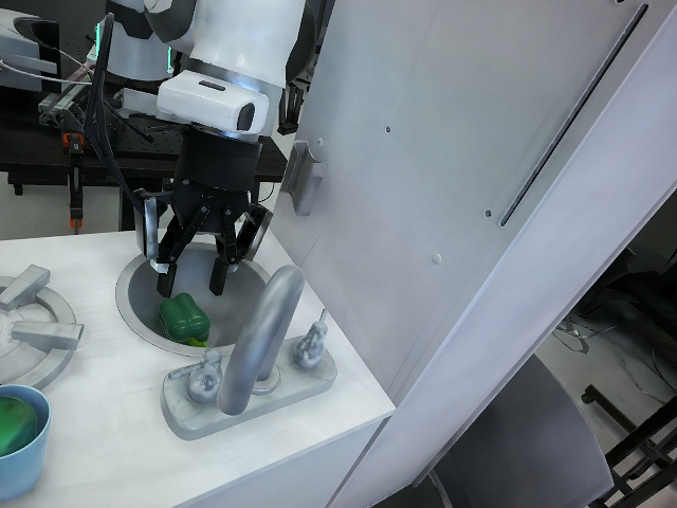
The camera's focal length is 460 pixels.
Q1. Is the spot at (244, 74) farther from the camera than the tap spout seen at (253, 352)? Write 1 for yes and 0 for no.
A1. 1

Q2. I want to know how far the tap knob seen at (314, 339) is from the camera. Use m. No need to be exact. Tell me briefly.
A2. Depth: 0.41 m.

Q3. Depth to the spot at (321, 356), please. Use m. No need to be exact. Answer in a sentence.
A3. The depth is 0.42 m.

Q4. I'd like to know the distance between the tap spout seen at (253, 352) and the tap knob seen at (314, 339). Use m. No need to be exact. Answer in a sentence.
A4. I get 0.15 m.

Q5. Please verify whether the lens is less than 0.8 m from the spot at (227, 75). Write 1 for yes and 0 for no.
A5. 1

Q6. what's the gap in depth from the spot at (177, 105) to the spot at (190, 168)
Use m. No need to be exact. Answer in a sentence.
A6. My estimate is 0.07 m.

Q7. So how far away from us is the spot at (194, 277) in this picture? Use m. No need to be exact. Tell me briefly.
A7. Looks like 0.54 m.

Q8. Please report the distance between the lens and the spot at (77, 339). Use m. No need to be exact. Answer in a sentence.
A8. That's 0.36 m.

